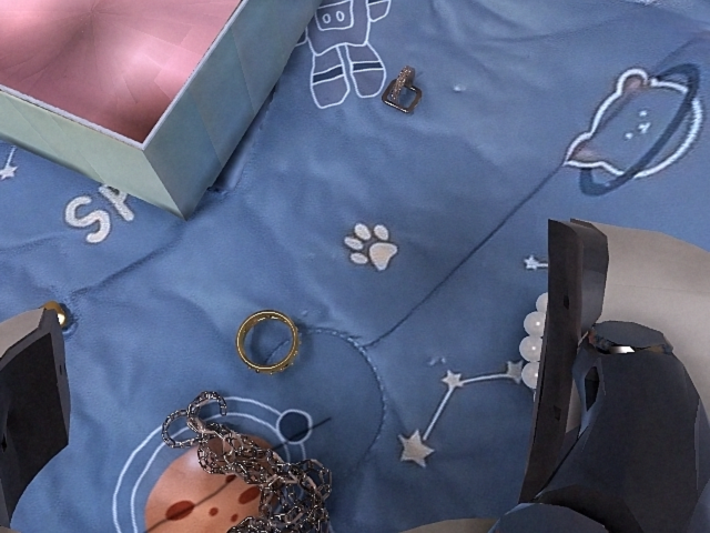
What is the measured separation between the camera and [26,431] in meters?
0.09

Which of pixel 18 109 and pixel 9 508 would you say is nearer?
pixel 9 508

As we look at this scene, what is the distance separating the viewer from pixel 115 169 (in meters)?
0.22

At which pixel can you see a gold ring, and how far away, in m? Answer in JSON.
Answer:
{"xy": [266, 314], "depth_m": 0.217}

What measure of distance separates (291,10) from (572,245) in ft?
0.71

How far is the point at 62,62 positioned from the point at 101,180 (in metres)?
0.07

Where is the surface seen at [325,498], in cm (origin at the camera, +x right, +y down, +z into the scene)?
(-1.0, 8.2, 20.2)

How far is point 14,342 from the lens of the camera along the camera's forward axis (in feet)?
0.28

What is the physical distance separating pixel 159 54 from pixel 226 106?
0.204 feet

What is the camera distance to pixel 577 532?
0.03 m

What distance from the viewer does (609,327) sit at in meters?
0.06

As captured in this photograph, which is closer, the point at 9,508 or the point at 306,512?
the point at 9,508

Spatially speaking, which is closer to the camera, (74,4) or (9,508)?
(9,508)

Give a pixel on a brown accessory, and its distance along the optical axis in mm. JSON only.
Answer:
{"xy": [405, 77], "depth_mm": 246}

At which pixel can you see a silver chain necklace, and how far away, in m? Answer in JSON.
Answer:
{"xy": [316, 502], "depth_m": 0.200}

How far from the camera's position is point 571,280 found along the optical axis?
8.0 cm

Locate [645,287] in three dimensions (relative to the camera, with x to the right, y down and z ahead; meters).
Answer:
(0.033, 0.002, 0.064)

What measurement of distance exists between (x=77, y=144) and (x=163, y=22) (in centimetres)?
9.3

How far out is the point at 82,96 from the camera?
26.2 centimetres

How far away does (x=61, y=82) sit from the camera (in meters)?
0.26
